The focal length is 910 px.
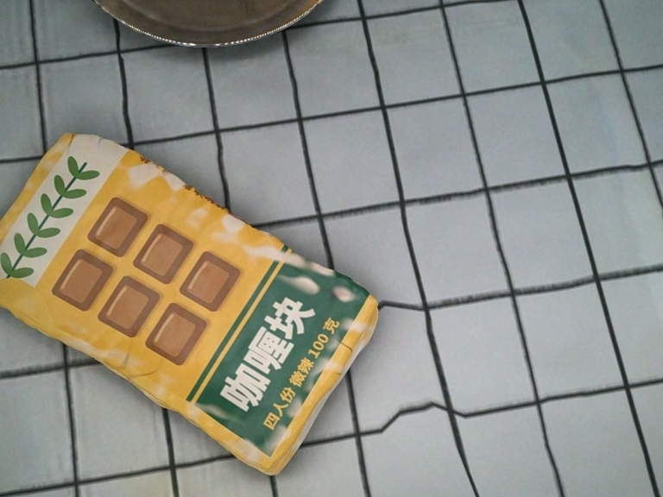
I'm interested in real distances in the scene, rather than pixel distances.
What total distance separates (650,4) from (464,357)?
197 mm

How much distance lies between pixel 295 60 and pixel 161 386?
0.163 m

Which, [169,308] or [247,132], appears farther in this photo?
[247,132]

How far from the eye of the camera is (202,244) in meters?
0.373

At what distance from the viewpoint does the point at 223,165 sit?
407mm

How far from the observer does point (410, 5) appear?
0.433m

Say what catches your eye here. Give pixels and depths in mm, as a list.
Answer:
- yellow curry box [72,233]: 374 mm

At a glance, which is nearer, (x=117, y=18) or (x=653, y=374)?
(x=653, y=374)

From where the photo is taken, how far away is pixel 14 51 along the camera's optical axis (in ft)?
1.382

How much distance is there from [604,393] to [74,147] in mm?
246

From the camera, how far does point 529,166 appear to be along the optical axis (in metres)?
0.411

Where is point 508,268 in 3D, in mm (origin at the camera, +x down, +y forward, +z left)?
(9, 396, -77)

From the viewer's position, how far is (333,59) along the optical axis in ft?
1.391

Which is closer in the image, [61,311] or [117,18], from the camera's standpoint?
[61,311]

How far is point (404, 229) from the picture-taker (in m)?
0.400

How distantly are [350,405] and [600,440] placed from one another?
0.104 meters

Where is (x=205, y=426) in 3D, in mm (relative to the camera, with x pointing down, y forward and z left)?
(69, 355, 49)

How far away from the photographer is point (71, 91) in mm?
416
